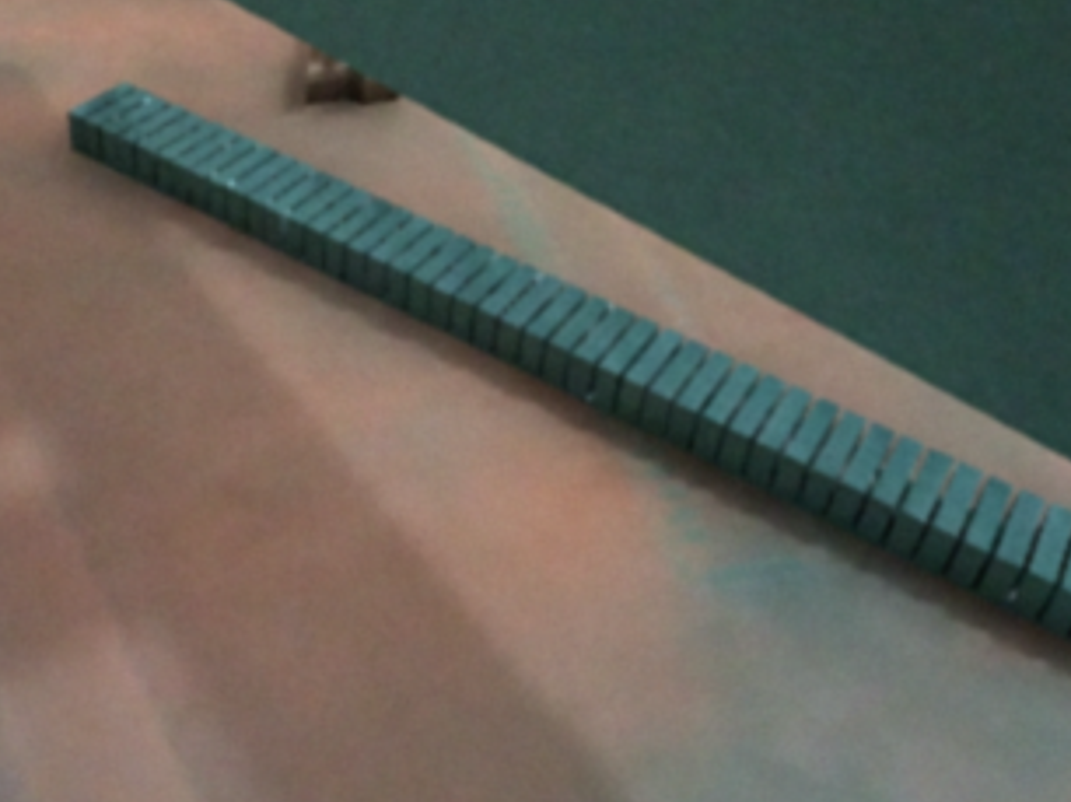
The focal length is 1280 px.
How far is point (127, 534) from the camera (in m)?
0.331
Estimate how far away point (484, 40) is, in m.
0.337
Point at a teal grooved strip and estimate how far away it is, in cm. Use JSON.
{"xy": [750, 443], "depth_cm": 36.0}
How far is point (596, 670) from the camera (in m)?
0.311
